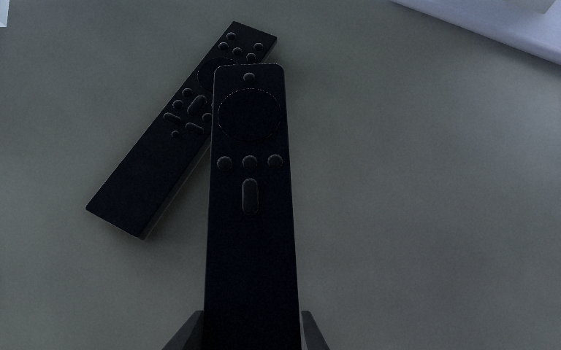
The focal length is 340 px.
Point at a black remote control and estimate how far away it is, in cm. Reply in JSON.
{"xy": [247, 310], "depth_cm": 12.8}
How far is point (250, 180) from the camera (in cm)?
14.8
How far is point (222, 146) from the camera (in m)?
0.157
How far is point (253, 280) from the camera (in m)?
0.133
